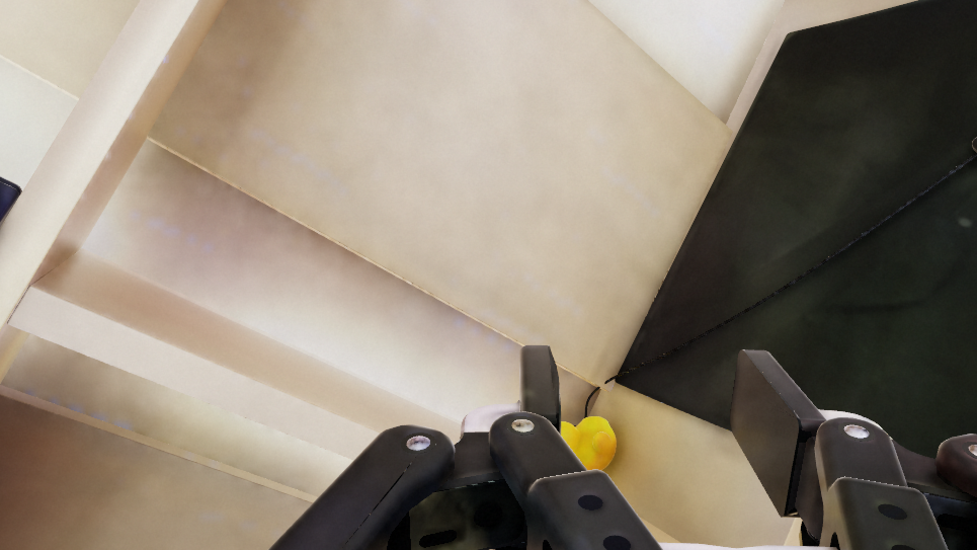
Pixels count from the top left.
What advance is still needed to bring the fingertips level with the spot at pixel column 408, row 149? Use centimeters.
41.0cm

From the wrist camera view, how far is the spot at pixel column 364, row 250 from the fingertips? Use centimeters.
41.0cm

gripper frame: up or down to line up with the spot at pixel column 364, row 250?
down

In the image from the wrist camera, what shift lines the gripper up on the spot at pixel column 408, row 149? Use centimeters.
11.7cm to the left, 0.3cm up

